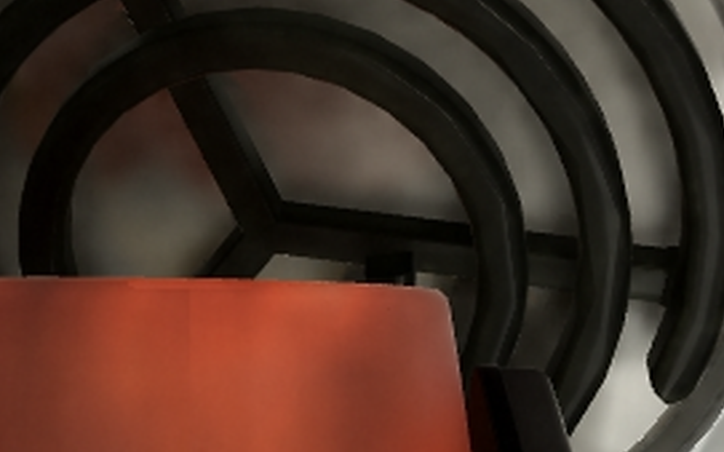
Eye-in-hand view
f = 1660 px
- From where this photo was taken, how far away is the surface at (x=519, y=220)? Measure in inches.
= 7.2
- Give me the depth of the surface at (x=241, y=402). Measure in inches.
= 4.7
- distance from camera to the surface at (x=591, y=36)? Measure in inches.
= 7.2
- What depth would a depth sensor at the camera report for the surface at (x=287, y=41)? Measure in inches.
= 6.9
- Quick one: depth of the surface at (x=578, y=346)? Measure in inches.
= 7.5
- Report the depth value at the surface at (x=570, y=119). Measure in inches.
= 7.0
- The surface at (x=431, y=209) — depth? Measure in inches.
= 7.7
- Estimate the true distance between the surface at (x=591, y=36) and the surface at (x=431, y=209). Measure in inches.
= 1.1
